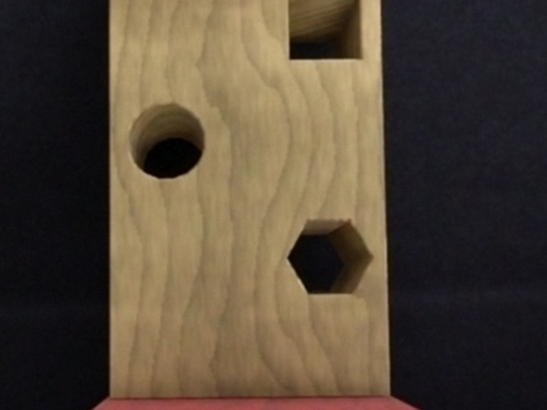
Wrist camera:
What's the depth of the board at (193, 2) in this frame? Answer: 144 millimeters
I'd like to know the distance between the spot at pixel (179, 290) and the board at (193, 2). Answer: 62 millimeters
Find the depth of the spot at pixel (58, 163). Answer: 193 millimeters
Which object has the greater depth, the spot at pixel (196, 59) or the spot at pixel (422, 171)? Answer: the spot at pixel (422, 171)
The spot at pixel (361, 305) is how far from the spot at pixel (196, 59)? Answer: 63 millimeters
